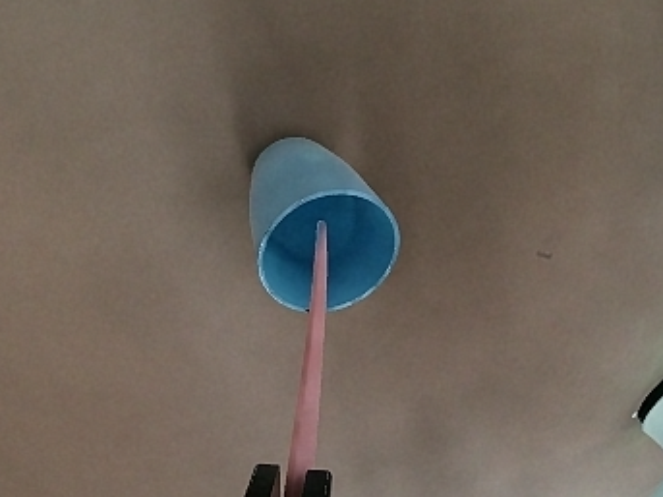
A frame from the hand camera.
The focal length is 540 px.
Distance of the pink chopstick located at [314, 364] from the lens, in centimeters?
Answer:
19 centimeters
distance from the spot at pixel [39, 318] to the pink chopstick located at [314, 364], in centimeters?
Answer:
29 centimeters
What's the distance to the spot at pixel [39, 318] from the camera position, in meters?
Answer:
0.38 meters
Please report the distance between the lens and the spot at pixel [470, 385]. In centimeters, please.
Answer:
57 centimeters
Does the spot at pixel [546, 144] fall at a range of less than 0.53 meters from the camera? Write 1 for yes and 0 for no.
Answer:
1
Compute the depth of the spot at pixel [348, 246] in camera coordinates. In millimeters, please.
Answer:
339 millimeters
